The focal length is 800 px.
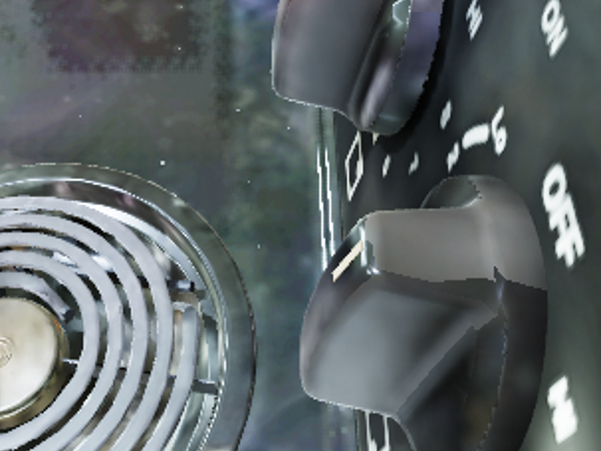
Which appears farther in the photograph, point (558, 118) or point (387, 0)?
point (387, 0)

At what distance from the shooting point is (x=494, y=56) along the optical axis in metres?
0.138

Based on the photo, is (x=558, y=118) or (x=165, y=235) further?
(x=165, y=235)

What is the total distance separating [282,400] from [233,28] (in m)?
0.246

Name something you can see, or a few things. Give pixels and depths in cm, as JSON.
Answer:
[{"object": "stove knob", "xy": [451, 295], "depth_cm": 11.4}]

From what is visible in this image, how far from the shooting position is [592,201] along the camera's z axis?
0.346 feet

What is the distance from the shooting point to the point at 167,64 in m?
0.487

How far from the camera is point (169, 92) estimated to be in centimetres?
47.4

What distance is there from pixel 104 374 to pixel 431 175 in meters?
0.246

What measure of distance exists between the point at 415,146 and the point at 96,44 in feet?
1.234

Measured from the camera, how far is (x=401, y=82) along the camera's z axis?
0.163m

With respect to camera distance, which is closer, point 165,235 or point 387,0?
point 387,0

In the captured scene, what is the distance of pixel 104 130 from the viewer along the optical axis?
0.461 m

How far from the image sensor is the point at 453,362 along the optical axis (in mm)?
124

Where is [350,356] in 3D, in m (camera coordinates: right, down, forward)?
(0.008, 0.021, 0.131)

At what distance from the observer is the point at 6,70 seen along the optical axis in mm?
494

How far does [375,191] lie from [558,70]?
0.085 metres

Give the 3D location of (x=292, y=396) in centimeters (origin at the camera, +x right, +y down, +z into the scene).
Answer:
(-0.4, 7.7, 36.7)
